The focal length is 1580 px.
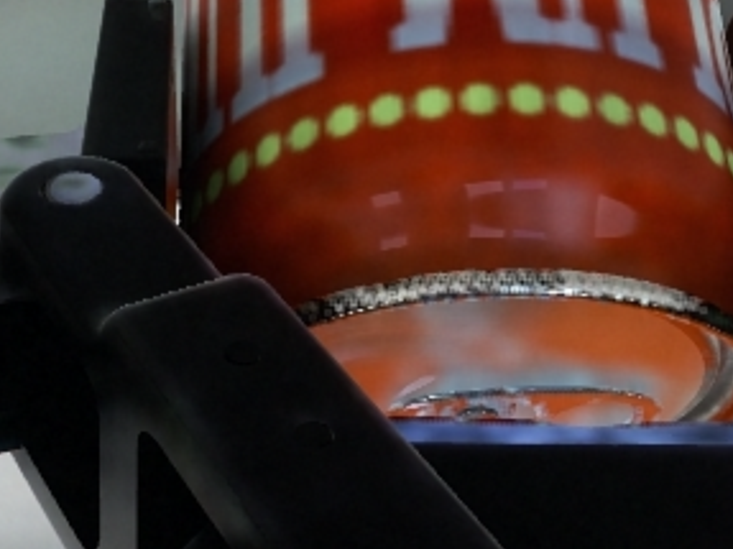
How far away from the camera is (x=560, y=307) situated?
0.443 feet

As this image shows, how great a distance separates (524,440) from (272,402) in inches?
0.75

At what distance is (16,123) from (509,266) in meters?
0.21

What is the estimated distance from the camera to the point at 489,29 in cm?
13.6

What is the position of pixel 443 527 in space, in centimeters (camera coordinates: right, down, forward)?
(0.4, 1.4, 8.7)

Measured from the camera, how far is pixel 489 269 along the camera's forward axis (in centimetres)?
12.7

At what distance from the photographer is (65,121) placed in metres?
0.31

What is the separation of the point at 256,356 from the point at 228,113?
0.05 m

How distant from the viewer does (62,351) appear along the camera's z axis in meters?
0.12

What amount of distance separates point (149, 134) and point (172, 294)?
0.115ft

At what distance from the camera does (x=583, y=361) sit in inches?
5.60

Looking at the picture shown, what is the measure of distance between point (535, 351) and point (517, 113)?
0.02 meters

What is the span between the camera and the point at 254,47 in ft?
0.48

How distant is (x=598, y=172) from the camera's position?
132 mm

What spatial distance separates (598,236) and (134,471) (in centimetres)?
4.6

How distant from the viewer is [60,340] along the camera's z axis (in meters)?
0.12

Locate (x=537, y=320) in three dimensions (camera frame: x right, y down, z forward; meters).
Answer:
(0.014, 0.004, 0.136)

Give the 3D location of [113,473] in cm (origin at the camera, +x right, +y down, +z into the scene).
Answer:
(-1.8, 1.4, 10.9)
